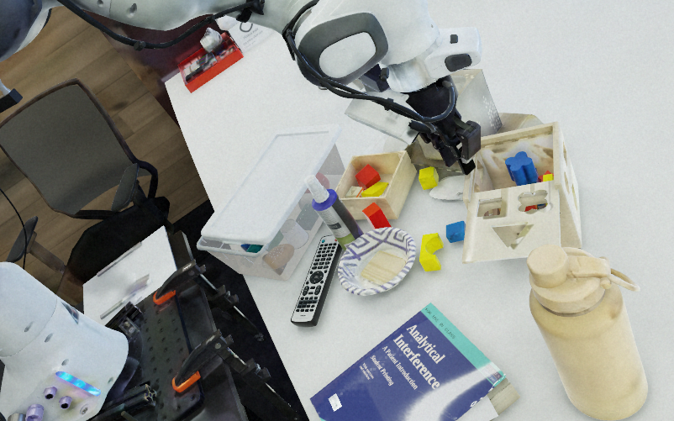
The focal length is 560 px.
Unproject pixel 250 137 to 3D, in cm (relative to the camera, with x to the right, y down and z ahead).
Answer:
(-25.8, -21.6, 163.7)

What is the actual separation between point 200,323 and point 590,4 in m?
1.10

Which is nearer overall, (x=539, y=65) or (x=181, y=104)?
(x=539, y=65)

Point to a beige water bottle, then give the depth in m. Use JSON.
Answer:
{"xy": [616, 366], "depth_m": 0.613}

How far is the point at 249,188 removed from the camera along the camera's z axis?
1.21m

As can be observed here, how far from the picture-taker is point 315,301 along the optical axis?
1.01m

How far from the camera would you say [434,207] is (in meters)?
1.08

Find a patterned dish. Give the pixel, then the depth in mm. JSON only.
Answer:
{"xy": [387, 243], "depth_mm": 1045}

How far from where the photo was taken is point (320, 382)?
0.92 m

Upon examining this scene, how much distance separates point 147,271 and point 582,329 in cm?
82.2

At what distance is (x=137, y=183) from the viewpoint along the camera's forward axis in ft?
6.65

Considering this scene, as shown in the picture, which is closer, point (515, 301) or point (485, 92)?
point (515, 301)

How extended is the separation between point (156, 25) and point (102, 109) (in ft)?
5.34

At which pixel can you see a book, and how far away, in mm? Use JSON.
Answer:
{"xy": [383, 417], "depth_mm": 773}

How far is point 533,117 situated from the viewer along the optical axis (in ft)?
3.43

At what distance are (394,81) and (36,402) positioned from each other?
0.69 m

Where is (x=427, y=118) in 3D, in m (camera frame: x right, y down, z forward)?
(0.100, -0.102, 0.624)

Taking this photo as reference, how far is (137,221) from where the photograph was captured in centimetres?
218.9

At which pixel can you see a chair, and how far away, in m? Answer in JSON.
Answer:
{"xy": [58, 123], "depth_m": 2.160}

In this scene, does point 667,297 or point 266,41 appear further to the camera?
point 266,41

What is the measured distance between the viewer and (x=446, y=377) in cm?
77.0
